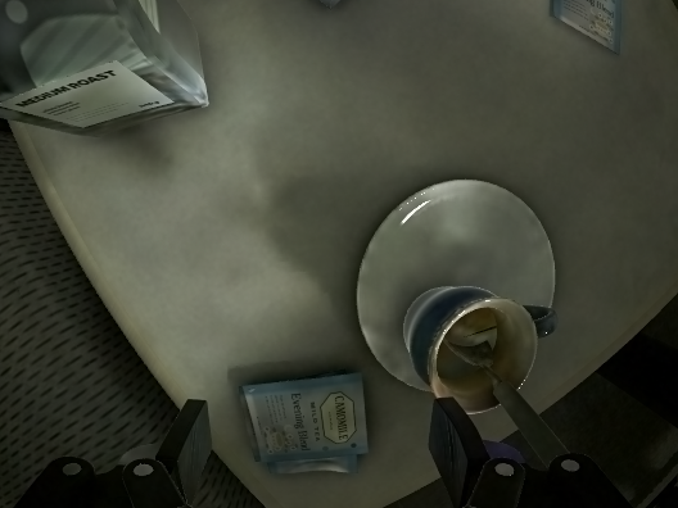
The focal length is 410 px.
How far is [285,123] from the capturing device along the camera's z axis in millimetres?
243

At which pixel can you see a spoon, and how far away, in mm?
[507, 398], 186 mm

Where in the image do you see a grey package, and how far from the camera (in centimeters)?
[109, 17], 10.9 centimeters

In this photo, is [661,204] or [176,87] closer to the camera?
[176,87]

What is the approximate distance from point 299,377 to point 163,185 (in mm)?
156

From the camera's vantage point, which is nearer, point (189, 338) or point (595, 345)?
point (189, 338)

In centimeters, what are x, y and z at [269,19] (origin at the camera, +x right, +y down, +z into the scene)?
(-4.3, -15.0, 23.1)

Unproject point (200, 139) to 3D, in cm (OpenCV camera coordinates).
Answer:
(-8.6, -7.2, 24.0)

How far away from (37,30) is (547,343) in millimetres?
352

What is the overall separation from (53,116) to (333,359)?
22.3 centimetres

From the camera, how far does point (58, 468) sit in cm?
7.7

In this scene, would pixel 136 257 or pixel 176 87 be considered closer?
pixel 176 87

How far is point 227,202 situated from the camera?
248 millimetres

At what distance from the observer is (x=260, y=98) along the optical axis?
0.784ft

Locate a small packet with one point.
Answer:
(349, 466)

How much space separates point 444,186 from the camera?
0.795ft

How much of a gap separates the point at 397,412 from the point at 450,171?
0.17 meters

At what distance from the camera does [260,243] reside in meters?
0.25

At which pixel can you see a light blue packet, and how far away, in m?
(333, 411), 0.258 m

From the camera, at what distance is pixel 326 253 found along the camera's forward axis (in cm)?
25.7

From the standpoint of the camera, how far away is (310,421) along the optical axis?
25.7cm
